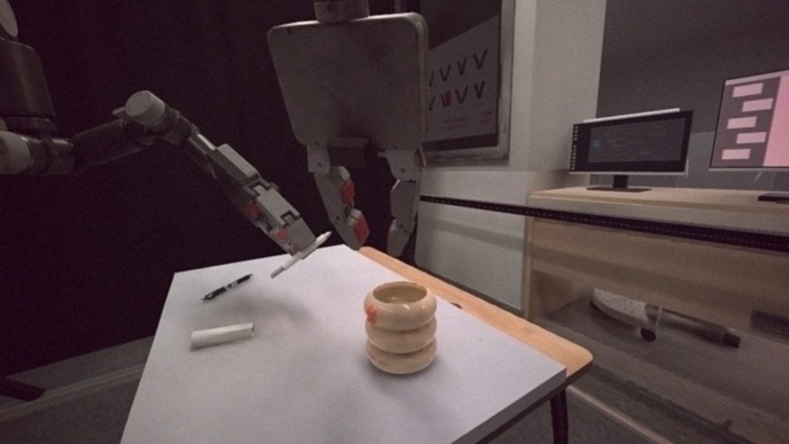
Teleop here, how wide is the cream pen holder cup at 407,336 so I can set the jaws?
=> 100 millimeters
how far the white marker pen at 294,259 from the cream pen holder cup at 407,336
=> 252 millimeters
How far is the white glue stick at 219,335 from me, looking through this camera?
=> 484 millimeters
